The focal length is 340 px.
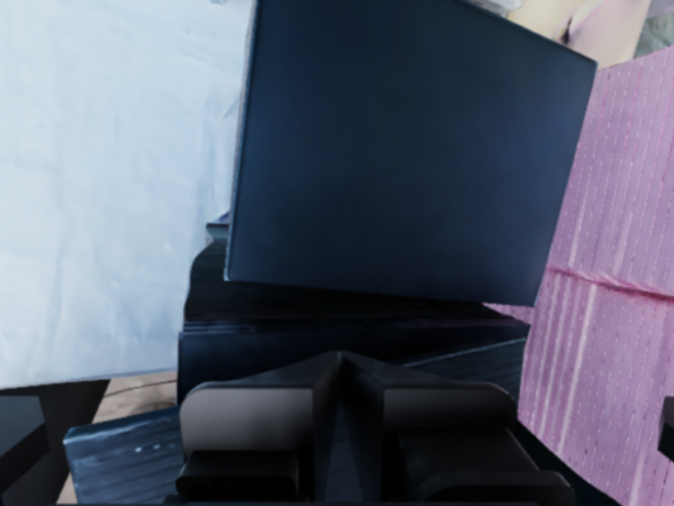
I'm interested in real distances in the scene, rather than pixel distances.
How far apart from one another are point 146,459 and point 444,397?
4.45 inches

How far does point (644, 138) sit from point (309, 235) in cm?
24.3

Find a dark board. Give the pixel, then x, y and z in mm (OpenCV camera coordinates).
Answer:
(407, 194), at (39, -32, 188)

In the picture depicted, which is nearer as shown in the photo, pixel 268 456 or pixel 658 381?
pixel 268 456

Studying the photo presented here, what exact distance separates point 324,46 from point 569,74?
15.7cm

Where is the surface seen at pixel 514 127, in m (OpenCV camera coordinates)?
(0.104, -0.074, 0.206)

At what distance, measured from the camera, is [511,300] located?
8.90 inches

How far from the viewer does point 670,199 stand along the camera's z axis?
22.2 cm

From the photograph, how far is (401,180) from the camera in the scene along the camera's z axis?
186mm

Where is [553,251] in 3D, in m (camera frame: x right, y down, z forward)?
(0.187, -0.001, 0.297)

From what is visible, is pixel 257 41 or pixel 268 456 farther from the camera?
pixel 257 41

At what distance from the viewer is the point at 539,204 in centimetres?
22.2

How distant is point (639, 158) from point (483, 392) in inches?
10.34

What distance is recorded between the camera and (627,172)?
24.7cm

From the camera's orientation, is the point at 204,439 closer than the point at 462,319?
Yes

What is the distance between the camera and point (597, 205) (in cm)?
26.5

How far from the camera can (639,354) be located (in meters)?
0.240

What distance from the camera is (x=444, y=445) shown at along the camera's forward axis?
0.066m
